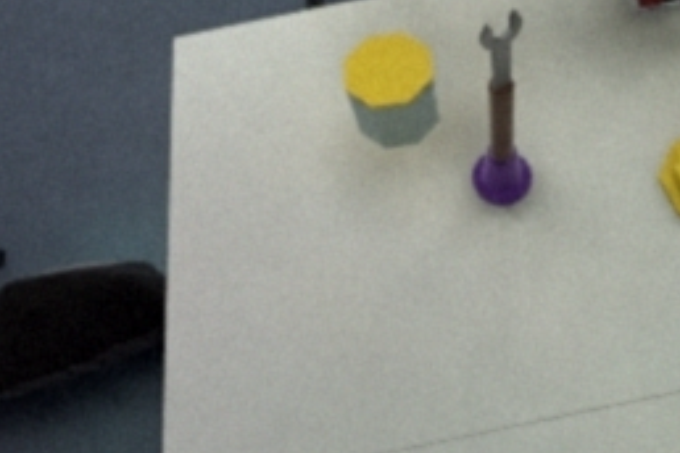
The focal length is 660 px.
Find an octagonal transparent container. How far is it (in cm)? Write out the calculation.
Pixel: (399, 77)
Edges: (383, 34), (399, 146)
Span in the image = √((399 - 383)² + (146 - 34)²) = 113 px
Real span ≈ 9.0 cm
Distance = focal length · real span / span in the image = 660 · 9.0 / 113 = 52.6 cm
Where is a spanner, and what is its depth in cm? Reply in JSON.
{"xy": [504, 109], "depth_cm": 41.8}
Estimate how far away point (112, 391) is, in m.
1.284
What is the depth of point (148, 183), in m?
1.534
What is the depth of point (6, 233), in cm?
150.3
